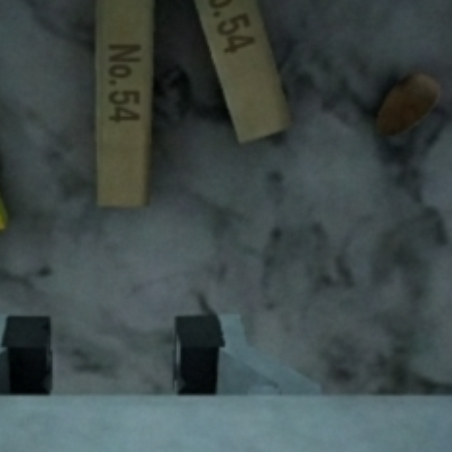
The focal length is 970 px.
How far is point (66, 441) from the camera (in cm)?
15.5
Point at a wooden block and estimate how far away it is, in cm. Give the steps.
Location: (130, 167)
Edges: (96, 93), (150, 93)
Span in the image = 150 - 96 = 54 px
Real span ~ 1.5 cm
Distance = focal length * real span / span in the image = 970 * 1.5 / 54 = 26.9 cm
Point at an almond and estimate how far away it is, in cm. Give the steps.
Location: (392, 123)
Edges: (379, 131), (434, 76)
Span in the image = sqrt((434 - 379)**2 + (131 - 76)**2) = 78 px
Real span ~ 2.2 cm
Distance = focal length * real span / span in the image = 970 * 2.2 / 78 = 27.4 cm
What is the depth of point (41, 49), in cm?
28.7
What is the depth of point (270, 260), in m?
0.319
